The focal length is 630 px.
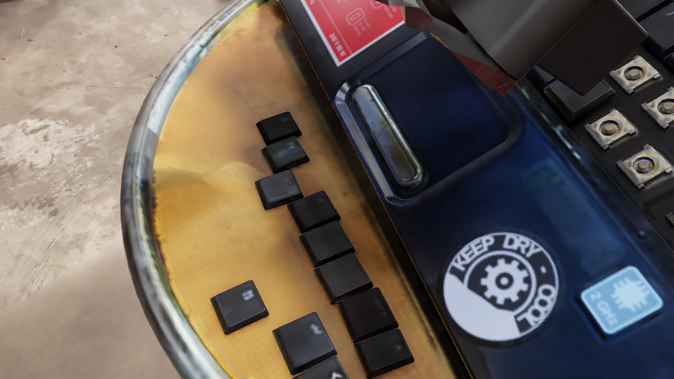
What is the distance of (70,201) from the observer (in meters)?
1.025

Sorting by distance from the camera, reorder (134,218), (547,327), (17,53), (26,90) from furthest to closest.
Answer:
(17,53)
(26,90)
(134,218)
(547,327)

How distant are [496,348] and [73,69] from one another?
126.2 cm

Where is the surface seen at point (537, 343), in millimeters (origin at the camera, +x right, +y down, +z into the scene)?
(60, 46, 186)

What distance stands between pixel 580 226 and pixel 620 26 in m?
0.065

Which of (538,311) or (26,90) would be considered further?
(26,90)

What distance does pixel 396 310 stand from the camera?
231 millimetres

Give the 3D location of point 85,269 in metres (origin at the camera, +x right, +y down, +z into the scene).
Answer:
(-0.374, 0.119, 0.930)

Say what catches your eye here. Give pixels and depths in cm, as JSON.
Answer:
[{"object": "blank keycap", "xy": [340, 282], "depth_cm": 23.7}, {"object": "black keycap", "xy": [244, 310], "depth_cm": 23.3}]

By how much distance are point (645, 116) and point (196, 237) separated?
17.5 cm

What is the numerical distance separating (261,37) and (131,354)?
0.612 metres

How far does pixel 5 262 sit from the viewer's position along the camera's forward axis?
0.952m

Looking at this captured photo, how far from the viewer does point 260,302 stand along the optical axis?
23.4cm

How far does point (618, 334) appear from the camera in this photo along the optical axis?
177 mm

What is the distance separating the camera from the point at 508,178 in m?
0.216

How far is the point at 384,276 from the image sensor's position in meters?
0.241

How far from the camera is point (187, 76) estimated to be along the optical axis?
333mm

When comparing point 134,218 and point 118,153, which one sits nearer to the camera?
point 134,218
